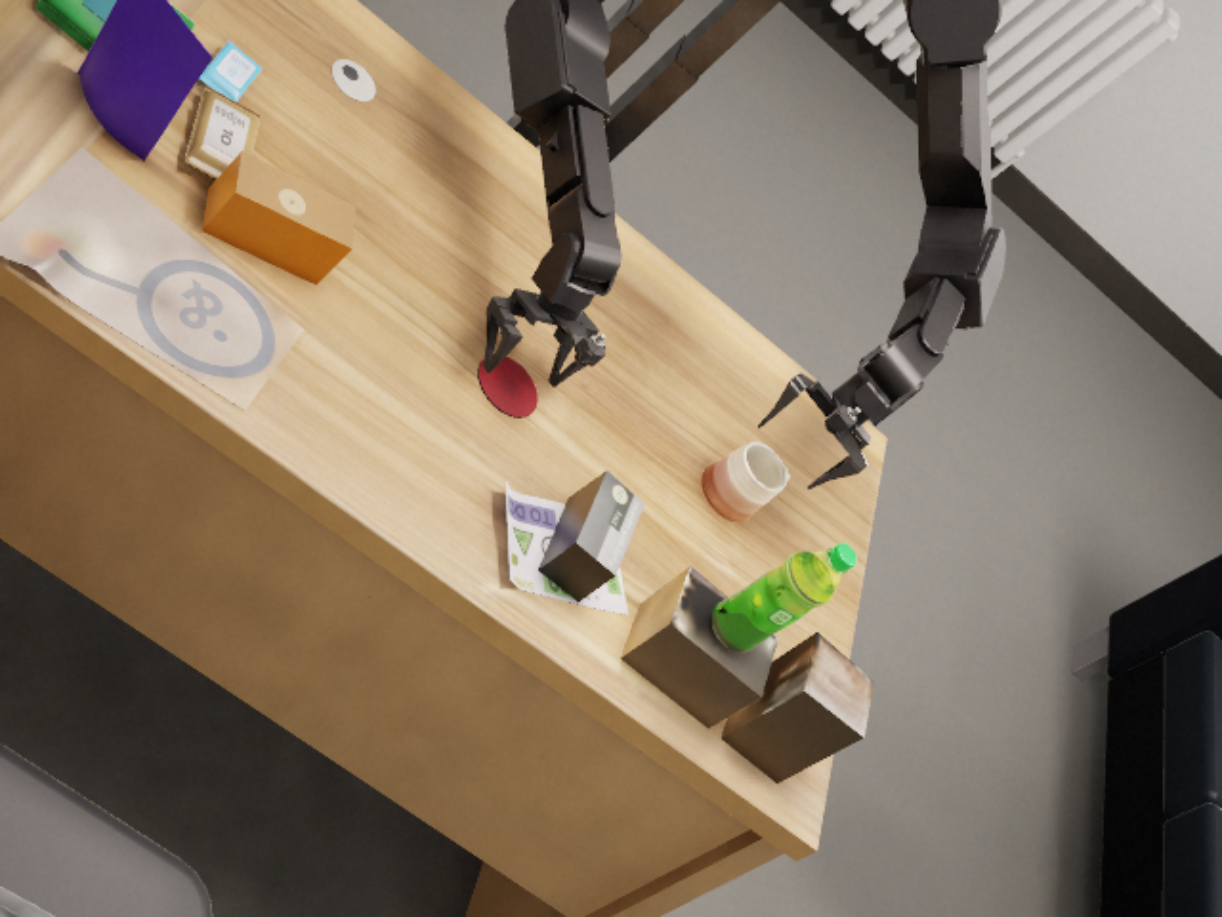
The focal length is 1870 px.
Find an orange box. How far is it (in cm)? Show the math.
Location: (281, 203)
Edges: (210, 185), (349, 253)
Apparent span = sqrt((349 - 210)^2 + (253 - 185)^2) = 155 px
Real span ≈ 17.6 cm
Depth = focal length * real span / apparent span = 1870 * 17.6 / 155 = 212.3 cm
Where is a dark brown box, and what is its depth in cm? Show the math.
Location: (718, 684)
Edges: (643, 601), (759, 698)
Apparent span = sqrt((759 - 643)^2 + (698 - 601)^2) = 151 px
Real span ≈ 18.6 cm
Depth = focal length * real span / apparent span = 1870 * 18.6 / 151 = 230.3 cm
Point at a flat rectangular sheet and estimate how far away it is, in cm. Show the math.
Location: (94, 266)
Edges: (32, 194), (263, 383)
Apparent span = sqrt((263 - 32)^2 + (383 - 194)^2) = 298 px
Real span ≈ 31.4 cm
Depth = focal length * real span / apparent span = 1870 * 31.4 / 298 = 197.0 cm
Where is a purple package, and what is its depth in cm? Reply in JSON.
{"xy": [142, 60], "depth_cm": 202.8}
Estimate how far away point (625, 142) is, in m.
2.77
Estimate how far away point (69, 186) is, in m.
2.02
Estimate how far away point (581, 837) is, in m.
2.42
